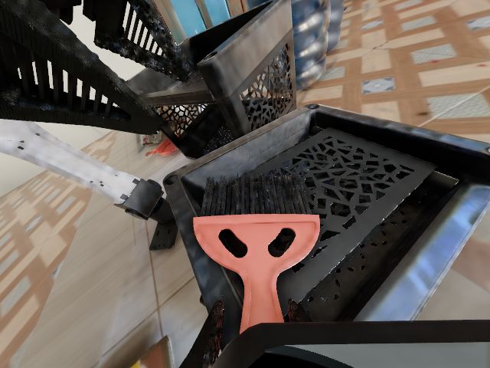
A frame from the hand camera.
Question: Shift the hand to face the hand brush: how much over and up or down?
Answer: It needs 14 millimetres right and 20 millimetres up.

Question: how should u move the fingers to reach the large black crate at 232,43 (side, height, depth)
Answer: 25 millimetres left, 245 millimetres up and 190 millimetres forward from the fingertips.

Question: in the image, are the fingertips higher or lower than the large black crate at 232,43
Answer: The fingertips are lower in the image.

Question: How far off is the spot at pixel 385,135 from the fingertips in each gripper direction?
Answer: 220 millimetres right, 117 millimetres up and 176 millimetres forward, relative to the hand.

